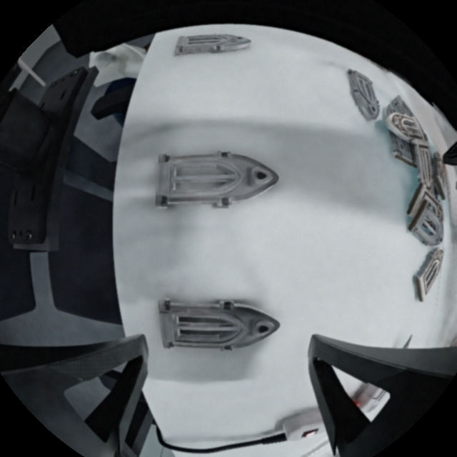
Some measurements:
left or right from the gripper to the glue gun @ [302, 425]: right
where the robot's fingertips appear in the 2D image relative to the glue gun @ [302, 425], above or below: above
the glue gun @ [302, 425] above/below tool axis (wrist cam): 11.7 cm down
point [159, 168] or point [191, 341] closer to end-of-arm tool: point [191, 341]
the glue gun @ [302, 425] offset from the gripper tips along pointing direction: 0.9 cm
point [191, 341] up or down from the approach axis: down
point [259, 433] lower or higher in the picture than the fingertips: lower
